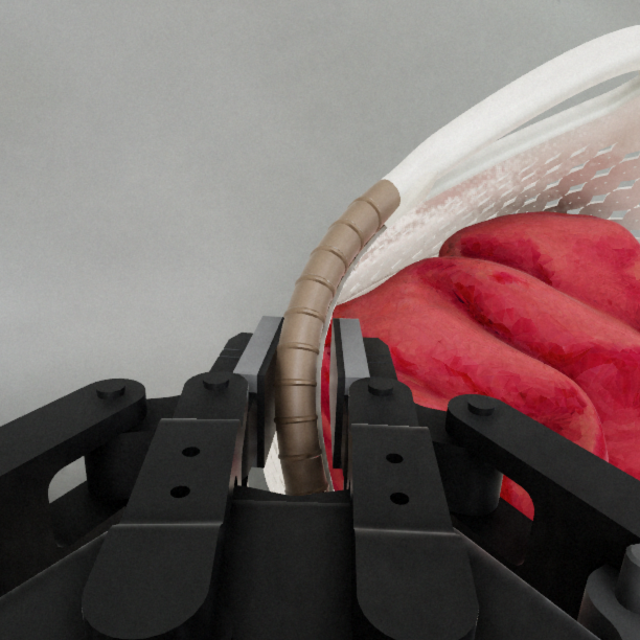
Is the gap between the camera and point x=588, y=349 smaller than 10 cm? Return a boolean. false
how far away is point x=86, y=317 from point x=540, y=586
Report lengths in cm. I get 26.3 cm.
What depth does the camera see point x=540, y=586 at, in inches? About 3.8 in from the camera.
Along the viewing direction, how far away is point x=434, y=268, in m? Roughly 0.251 m.
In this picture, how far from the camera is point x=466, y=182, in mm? Looks like 185 mm.
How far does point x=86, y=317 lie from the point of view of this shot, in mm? Roughly 306 mm from the viewpoint.
